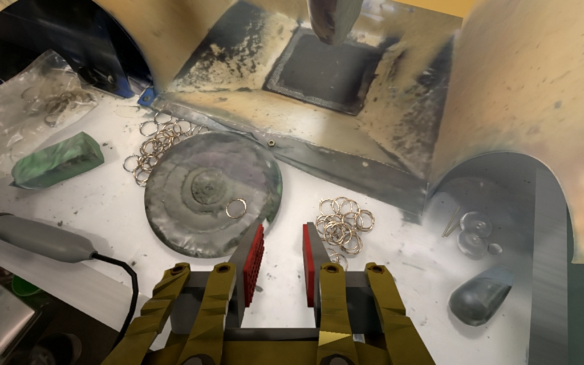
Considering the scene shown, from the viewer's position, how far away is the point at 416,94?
28.3cm

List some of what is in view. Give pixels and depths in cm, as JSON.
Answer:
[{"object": "grey tapered block", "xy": [471, 295], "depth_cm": 16.9}, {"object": "small translucent discs", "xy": [467, 239], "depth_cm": 20.0}, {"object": "green marbled block", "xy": [77, 159], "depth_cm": 21.6}, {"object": "grimy machine panel", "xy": [407, 83], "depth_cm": 29.6}]

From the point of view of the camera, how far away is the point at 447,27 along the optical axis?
0.314 m

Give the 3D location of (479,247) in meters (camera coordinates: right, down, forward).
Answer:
(0.169, 0.058, 0.198)

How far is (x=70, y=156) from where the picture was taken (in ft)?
0.702

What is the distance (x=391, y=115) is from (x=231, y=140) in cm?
20.1

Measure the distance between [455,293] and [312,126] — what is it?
0.210m

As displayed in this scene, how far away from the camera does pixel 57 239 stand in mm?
187

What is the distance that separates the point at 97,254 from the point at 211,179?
0.378ft

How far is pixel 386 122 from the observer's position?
11.00 inches

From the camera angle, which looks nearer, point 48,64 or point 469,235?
point 469,235

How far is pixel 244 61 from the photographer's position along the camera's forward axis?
318mm

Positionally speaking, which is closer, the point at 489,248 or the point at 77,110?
the point at 489,248

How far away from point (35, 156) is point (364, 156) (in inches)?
12.96

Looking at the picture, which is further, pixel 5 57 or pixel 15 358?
pixel 15 358

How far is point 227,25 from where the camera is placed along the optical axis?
31.7 cm

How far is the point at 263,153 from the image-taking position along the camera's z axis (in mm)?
219

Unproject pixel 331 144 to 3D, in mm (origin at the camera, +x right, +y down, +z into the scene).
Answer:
(44, -42, 246)
